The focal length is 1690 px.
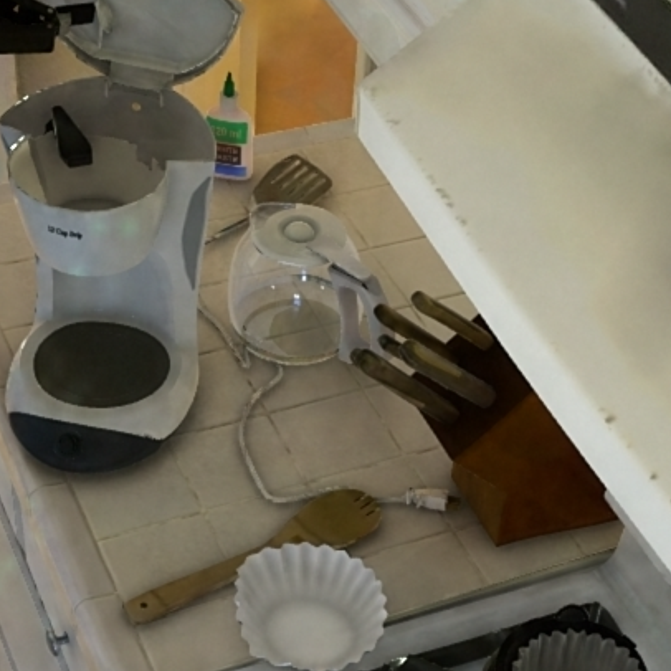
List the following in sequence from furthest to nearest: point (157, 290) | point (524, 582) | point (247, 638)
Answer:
point (157, 290), point (524, 582), point (247, 638)

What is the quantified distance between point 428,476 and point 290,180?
0.53 m

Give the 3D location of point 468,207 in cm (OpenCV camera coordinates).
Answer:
(8.0, -7.6, 101.6)

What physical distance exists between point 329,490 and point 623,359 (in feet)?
2.76

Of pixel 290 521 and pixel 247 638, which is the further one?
pixel 290 521

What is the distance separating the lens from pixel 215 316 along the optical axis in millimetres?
1929

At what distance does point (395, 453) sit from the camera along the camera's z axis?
1778 millimetres

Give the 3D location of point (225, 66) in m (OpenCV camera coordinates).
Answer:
(-0.204, -0.500, 3.221)

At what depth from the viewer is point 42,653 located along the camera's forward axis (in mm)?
1920

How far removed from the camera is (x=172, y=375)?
177.3cm

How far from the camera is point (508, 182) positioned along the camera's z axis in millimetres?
1021

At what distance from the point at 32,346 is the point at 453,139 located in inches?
33.21

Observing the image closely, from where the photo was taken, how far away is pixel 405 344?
1484mm

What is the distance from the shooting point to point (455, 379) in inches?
59.72

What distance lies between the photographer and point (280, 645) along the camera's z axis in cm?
157.3

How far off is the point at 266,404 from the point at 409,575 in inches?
11.01

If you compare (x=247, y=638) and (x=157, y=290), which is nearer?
(x=247, y=638)

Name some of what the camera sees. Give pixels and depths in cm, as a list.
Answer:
- wooden utensil [347,509]: 169.9 cm
- white coffee machine [147,210]: 159.3 cm
